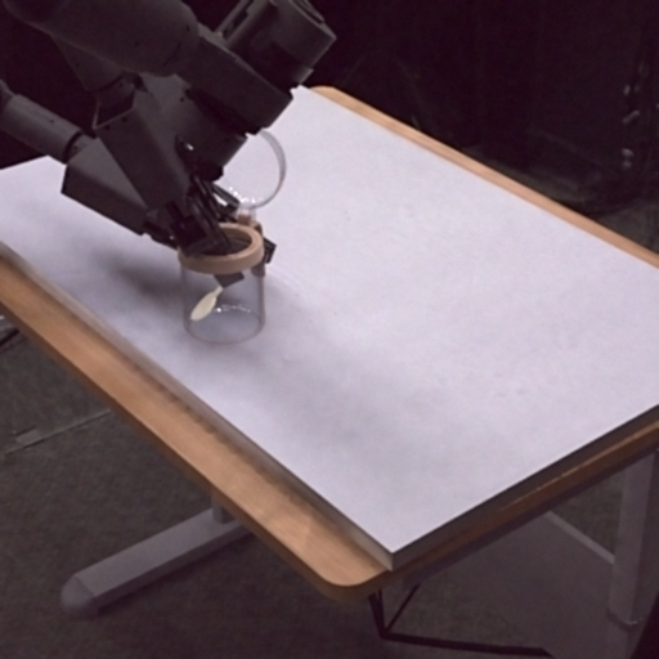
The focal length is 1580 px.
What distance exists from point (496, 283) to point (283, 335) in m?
0.237

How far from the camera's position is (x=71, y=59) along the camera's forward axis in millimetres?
1363

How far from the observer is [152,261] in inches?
65.37

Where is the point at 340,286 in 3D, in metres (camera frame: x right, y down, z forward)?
(0.011, -0.044, 1.617)

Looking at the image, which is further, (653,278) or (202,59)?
(653,278)

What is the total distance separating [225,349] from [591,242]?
0.434 metres

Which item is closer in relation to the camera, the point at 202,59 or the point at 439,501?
the point at 202,59

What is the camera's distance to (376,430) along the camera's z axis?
140.4 cm

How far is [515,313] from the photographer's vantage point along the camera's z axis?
1.572m

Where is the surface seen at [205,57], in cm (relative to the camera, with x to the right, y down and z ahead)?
(-8.3, -18.2, 105.8)

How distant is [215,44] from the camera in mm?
1061

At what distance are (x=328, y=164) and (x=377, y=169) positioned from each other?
59mm

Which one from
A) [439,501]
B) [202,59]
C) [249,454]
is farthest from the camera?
[249,454]

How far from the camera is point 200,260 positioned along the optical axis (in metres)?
1.460

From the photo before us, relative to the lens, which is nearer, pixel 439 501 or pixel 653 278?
pixel 439 501

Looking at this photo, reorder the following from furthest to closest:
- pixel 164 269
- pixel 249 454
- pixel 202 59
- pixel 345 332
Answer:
pixel 164 269 > pixel 345 332 > pixel 249 454 > pixel 202 59

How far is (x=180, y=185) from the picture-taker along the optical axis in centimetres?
140.0

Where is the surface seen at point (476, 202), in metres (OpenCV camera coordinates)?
(0.165, -0.142, 1.773)

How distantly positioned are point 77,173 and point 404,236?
0.368 m

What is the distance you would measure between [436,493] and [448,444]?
7.1cm

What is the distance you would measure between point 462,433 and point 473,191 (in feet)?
1.543

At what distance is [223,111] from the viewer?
3.643ft

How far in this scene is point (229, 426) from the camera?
4.653 ft
